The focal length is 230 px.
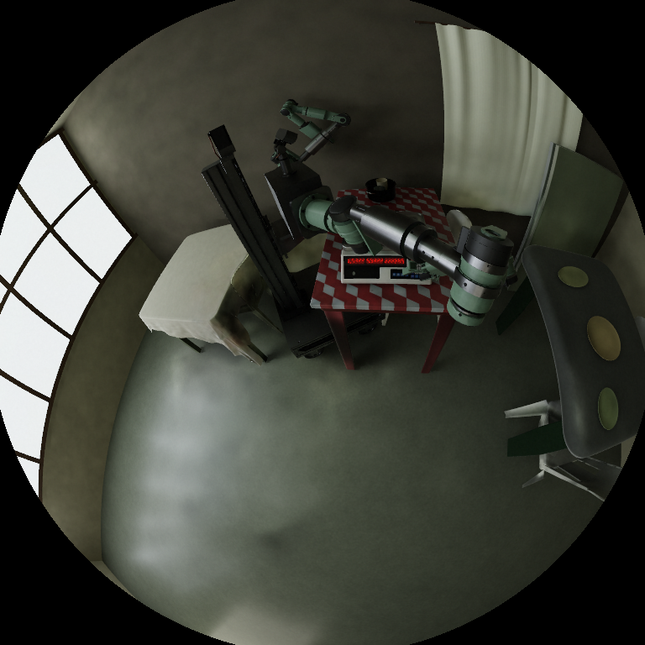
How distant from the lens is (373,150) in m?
1.093

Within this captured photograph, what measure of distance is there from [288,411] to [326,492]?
1.901 ft

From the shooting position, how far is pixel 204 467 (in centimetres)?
128.6

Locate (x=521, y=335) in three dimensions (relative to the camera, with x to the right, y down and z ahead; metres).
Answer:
(1.470, 0.096, 1.256)

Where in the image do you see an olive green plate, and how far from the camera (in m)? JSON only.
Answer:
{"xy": [566, 276], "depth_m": 0.634}

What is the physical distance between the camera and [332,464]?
46.37 inches

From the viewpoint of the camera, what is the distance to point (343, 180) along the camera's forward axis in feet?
4.339

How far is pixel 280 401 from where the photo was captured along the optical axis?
1455 mm

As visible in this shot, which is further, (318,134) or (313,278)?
(313,278)

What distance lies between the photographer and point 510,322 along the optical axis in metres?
1.143

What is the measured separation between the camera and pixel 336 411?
1.347 metres

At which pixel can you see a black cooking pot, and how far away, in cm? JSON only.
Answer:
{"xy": [385, 196], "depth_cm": 109.7}

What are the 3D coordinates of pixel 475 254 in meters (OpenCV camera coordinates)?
(0.193, -0.086, 0.236)

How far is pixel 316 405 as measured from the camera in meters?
1.394

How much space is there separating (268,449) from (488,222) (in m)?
2.223

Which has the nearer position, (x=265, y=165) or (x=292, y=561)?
(x=292, y=561)

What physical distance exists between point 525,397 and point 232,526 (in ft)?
6.985

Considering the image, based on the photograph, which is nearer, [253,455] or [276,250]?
[276,250]

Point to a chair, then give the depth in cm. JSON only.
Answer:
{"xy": [542, 459], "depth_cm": 60.4}

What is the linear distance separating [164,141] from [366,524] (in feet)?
9.446
